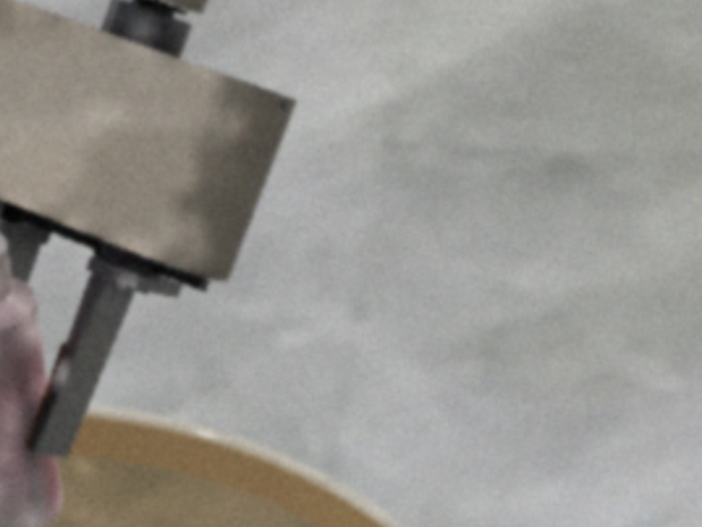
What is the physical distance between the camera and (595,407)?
2347mm

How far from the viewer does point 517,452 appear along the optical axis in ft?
7.580

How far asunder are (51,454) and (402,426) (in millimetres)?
1030

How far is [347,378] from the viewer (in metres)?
2.386

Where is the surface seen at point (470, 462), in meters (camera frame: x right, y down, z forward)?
(0.088, 0.148, 2.303)

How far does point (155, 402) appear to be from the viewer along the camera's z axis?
2374 mm

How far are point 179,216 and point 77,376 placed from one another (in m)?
0.088

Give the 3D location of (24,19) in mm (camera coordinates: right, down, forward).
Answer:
(-140, -104, 1328)

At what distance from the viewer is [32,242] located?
53.09 inches

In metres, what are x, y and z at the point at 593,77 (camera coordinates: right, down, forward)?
(0.209, -0.161, 2.695)

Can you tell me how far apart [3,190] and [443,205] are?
49.35 inches

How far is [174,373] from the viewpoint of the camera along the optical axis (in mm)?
2401

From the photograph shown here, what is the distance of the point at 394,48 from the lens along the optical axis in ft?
9.006

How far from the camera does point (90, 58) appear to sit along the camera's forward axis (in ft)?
4.300

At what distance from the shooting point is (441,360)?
2.399 metres
